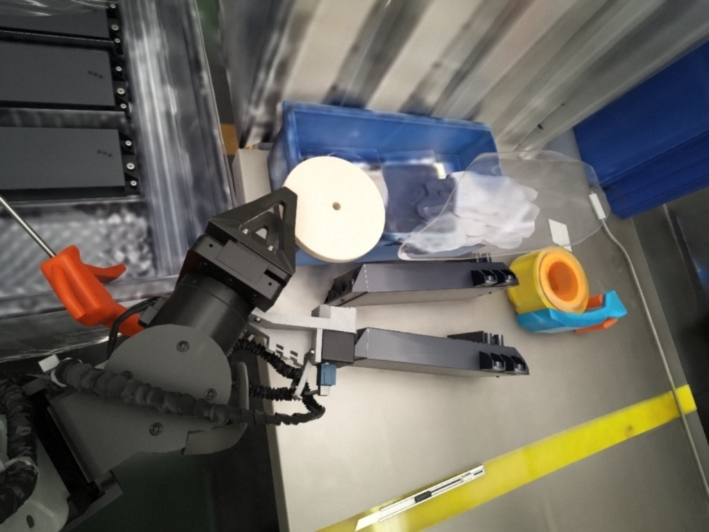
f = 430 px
* **true distance the orange air blow gun at (92, 299) to the cream polishing disc at (337, 231):** 8 inches
* **range the clear plastic bag at (570, 192) to pixel (376, 138):** 8 inches
* **pixel (353, 280)–pixel (179, 472) distance:** 32 inches
* **depth to pixel (134, 490):** 36 inches
